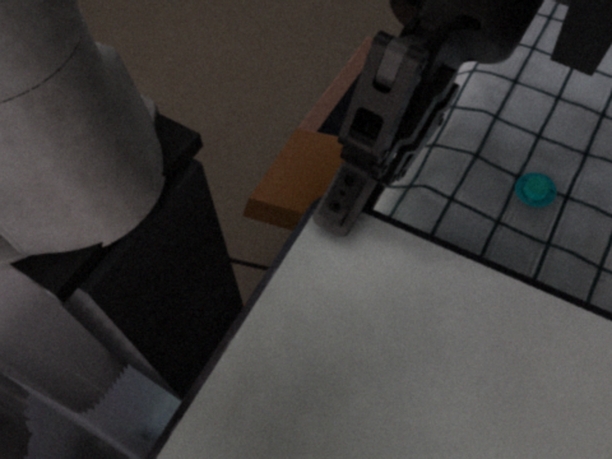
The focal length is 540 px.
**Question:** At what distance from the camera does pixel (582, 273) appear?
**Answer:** 39.4 centimetres.

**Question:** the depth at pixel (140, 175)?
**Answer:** 39.8 centimetres.

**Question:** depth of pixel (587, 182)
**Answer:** 43.3 centimetres.

